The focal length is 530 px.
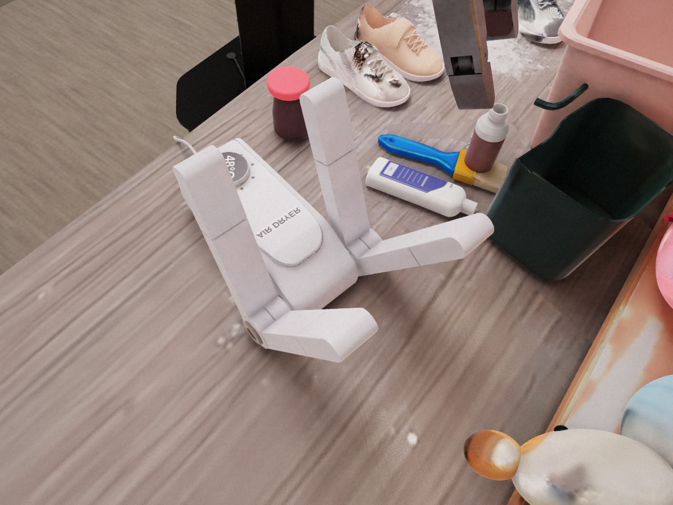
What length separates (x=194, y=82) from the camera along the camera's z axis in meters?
1.481

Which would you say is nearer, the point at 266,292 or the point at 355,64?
the point at 266,292

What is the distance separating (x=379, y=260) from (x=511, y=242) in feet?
0.578

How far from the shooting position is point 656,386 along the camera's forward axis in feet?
1.410

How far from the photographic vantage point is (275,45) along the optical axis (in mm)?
1243

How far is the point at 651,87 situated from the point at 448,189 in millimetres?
240

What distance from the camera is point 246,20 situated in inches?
49.01

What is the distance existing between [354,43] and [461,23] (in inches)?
13.25

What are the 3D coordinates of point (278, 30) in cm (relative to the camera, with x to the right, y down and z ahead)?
(-13.2, -51.0, 120.9)

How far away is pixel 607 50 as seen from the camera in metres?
0.547

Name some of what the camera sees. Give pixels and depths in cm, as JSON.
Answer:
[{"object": "white bottle", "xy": [431, 190], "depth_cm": 64.9}, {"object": "shiny silver shoe", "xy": [342, 62], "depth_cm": 75.7}, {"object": "white electric shoe dryer", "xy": [290, 269], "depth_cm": 54.1}, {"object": "dark green bin", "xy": [577, 184], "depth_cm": 68.1}]

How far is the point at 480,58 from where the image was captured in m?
0.480

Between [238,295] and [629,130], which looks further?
[629,130]

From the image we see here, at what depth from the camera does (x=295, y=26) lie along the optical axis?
1.245 metres

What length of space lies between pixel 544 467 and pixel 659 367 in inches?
7.22

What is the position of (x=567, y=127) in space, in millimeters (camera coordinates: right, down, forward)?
(259, -140, 589)

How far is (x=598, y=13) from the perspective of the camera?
2.637 ft

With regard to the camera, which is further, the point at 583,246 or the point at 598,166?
the point at 598,166
